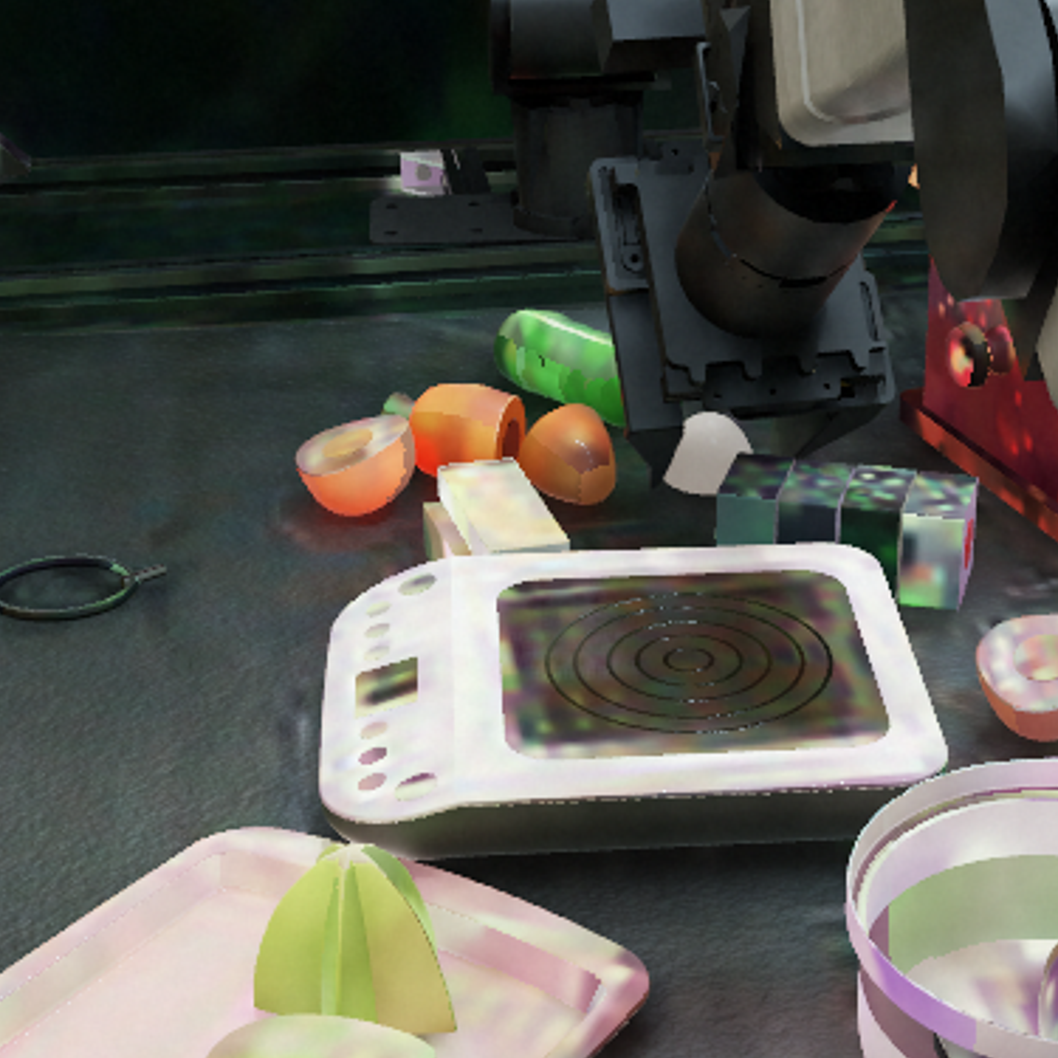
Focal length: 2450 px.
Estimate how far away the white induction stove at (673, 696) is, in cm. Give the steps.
Actual size ≈ 18.3 cm
Edges: (321, 714), (922, 684)
Apparent size = √((922 - 321)² + (714 - 684)²) = 602 px
Depth = focal length × actual size / apparent size = 2450 × 18.3 / 602 = 74.5 cm
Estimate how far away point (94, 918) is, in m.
0.668
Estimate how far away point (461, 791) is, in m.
0.688
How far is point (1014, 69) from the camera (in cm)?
44.1
